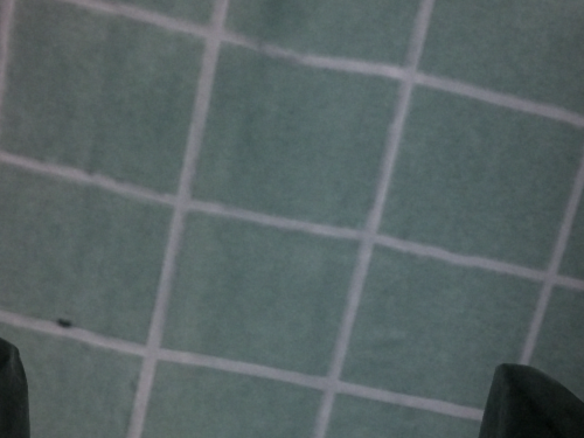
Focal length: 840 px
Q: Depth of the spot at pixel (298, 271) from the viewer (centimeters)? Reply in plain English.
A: Seen from the camera, the spot at pixel (298, 271) lies at a depth of 20.6 centimeters.
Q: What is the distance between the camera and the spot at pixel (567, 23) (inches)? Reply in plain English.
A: The spot at pixel (567, 23) appears at a camera distance of 7.7 inches.
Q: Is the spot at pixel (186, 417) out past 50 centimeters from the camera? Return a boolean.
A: False
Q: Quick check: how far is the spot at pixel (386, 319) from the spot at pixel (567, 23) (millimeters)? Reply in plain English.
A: The direct distance between the spot at pixel (386, 319) and the spot at pixel (567, 23) works out to 83 millimeters.
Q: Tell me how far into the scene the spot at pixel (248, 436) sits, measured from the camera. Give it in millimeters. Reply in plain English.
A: The spot at pixel (248, 436) sits 216 millimeters from the camera.
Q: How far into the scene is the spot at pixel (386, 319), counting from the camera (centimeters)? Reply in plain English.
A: The spot at pixel (386, 319) lies at roughly 20.9 centimeters from the camera.
